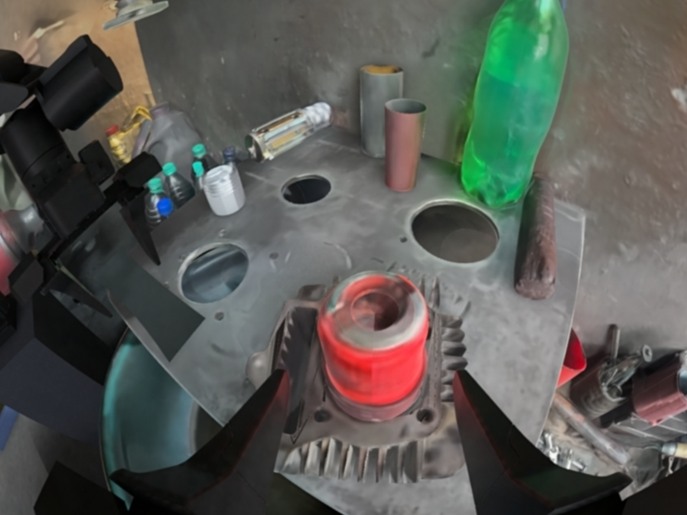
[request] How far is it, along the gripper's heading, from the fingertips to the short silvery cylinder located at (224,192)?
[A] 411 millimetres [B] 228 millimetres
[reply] B
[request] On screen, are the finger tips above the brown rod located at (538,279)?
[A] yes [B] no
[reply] B
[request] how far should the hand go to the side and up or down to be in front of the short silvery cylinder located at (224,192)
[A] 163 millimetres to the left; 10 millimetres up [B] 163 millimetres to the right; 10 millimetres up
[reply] A
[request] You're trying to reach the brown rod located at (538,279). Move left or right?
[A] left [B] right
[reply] B
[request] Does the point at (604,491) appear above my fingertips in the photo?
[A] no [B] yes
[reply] A
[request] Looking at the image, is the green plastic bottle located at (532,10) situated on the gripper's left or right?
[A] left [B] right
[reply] B
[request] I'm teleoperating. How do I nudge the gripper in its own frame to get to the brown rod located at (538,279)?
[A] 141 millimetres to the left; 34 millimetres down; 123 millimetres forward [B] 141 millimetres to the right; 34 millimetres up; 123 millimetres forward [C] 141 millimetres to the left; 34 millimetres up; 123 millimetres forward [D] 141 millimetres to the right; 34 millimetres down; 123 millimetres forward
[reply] D
